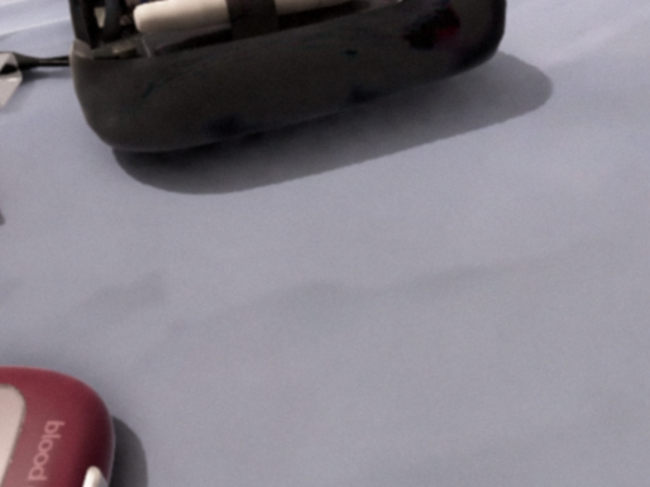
Prompt: Tell me the distance from the camera to the black kit case at (182, 106).
Response: 158 millimetres, roughly.

Prompt: In terms of depth, which comes first from the camera: the spot at (171, 20) or the spot at (376, 63)?
Response: The spot at (376, 63) is in front.

Prompt: How far away does the spot at (249, 77) sit from the point where this was shot?
Response: 160 millimetres from the camera.

